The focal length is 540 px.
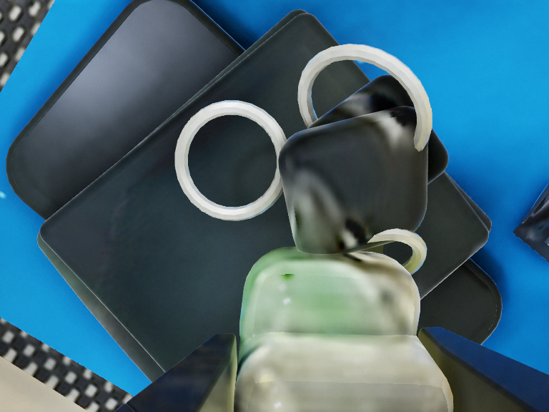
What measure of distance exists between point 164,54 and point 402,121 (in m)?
0.091

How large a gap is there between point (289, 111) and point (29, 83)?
0.285 feet

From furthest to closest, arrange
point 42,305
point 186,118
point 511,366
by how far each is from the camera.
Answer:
1. point 42,305
2. point 186,118
3. point 511,366

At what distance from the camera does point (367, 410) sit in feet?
0.268

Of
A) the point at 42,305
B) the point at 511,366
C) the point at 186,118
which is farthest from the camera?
the point at 42,305

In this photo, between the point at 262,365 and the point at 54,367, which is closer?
the point at 262,365

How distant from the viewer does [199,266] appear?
155mm

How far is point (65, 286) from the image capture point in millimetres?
184

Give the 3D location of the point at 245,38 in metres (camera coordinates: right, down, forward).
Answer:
(-0.009, -0.054, 0.175)

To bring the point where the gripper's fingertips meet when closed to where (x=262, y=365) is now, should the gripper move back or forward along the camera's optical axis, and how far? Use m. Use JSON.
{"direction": "back", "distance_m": 0.024}

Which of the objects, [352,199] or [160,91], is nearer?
[352,199]

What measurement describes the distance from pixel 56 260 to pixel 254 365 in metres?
0.098

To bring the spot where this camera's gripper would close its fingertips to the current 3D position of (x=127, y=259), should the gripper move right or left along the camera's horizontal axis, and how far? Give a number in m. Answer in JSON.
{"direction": "left", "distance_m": 0.050}

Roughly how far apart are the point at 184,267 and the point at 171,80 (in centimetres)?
5.7

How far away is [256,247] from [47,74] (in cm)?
8.8

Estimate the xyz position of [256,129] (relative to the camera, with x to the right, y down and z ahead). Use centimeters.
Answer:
(-0.5, -2.1, 15.1)

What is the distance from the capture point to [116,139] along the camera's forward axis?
16.7 cm

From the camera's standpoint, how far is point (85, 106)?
0.541 feet

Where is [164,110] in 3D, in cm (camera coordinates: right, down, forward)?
(-3.4, -2.9, 16.6)

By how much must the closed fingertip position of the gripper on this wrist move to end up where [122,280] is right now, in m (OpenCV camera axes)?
(-0.052, -0.009, 0.045)

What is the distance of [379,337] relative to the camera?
0.095m

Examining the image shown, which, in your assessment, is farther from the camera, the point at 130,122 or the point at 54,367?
the point at 54,367

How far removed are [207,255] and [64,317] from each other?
0.065 m

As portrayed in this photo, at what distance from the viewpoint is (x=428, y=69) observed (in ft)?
0.584

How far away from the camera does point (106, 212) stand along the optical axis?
0.152m

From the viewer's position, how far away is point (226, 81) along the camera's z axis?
149 millimetres

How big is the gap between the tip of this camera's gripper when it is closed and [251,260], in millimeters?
51
